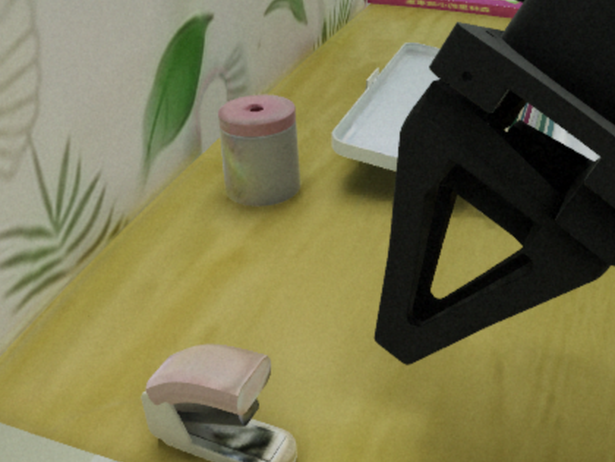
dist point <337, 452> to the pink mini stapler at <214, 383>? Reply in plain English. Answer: I get 6.4cm.
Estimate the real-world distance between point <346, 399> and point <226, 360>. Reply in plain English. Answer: Somewhere around 6.9cm.
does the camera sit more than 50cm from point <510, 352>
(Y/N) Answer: N
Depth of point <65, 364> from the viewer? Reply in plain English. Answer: 33.8cm, roughly.
